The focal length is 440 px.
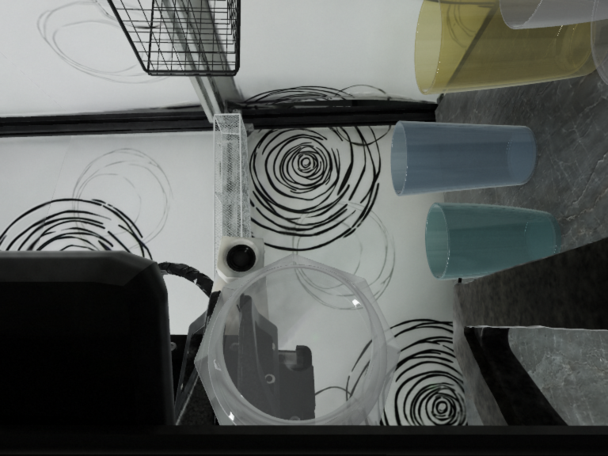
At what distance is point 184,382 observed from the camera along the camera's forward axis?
9.57 inches

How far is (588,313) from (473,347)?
4.2 centimetres

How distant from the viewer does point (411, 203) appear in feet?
2.790

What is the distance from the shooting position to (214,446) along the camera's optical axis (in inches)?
0.69

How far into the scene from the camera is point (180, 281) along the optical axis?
2.701 ft

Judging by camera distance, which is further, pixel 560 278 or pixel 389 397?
pixel 389 397

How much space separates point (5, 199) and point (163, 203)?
30.9 cm

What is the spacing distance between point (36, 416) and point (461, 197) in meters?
0.725

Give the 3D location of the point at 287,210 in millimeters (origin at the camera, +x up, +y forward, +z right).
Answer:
(33, 852, -31)

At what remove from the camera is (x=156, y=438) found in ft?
0.058

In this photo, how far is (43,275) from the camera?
20mm

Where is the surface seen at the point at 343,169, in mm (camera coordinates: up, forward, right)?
(114, 868, 78)

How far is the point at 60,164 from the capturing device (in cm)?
87.4

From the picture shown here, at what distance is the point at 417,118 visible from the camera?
0.858 metres

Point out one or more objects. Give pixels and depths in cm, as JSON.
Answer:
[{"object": "black wire basket", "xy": [185, 73], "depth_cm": 41.8}, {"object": "clear glass", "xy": [285, 324], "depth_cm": 14.6}, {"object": "white wire basket", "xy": [245, 146], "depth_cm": 80.5}, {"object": "tall blue glass", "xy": [448, 163], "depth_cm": 46.2}]

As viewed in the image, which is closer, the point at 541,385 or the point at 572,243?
the point at 572,243

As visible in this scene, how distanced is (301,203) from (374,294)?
0.220 meters

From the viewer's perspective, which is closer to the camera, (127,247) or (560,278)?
(560,278)
